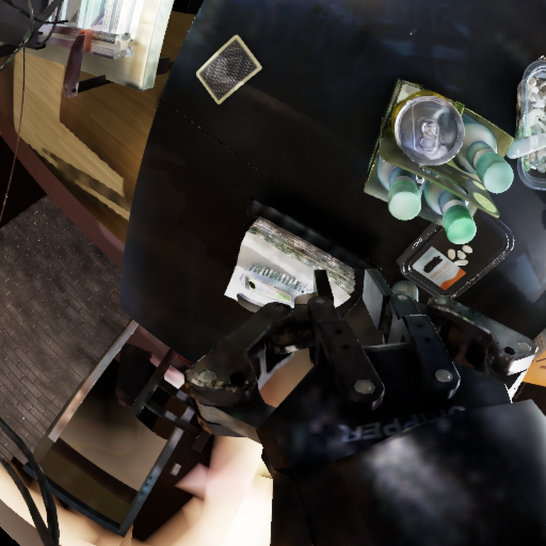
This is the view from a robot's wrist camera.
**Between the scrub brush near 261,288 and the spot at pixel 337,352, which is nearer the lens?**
Going with the spot at pixel 337,352.

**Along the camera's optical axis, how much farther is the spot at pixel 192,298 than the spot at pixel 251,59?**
Estimated 433 mm.

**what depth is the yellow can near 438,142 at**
It's about 159 mm away.

